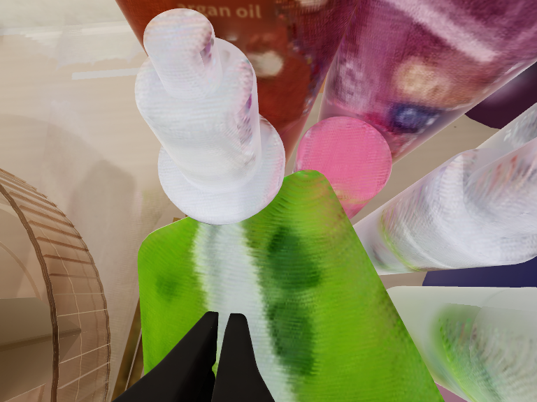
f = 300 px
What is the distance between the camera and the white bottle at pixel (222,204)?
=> I'd say 0.092m.
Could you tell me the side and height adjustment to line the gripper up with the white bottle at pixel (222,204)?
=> The offset is 0.001m to the left and 0.036m up.
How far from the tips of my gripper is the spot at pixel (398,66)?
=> The gap is 0.100m.
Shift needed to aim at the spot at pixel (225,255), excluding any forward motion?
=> Slide 0.001m to the left and 0.021m up.
